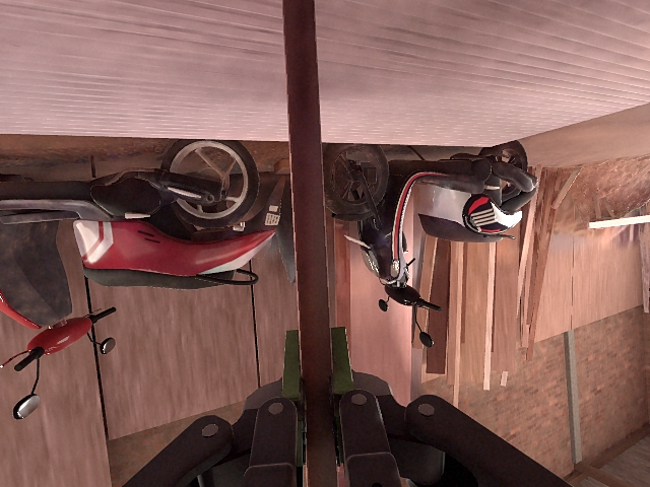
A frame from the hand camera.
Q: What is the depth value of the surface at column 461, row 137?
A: roughly 100.1 cm
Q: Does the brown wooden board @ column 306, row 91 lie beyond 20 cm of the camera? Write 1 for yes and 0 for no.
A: 0
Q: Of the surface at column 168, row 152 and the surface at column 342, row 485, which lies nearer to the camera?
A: the surface at column 342, row 485
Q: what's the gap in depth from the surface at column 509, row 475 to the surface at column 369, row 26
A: roughly 31.1 cm
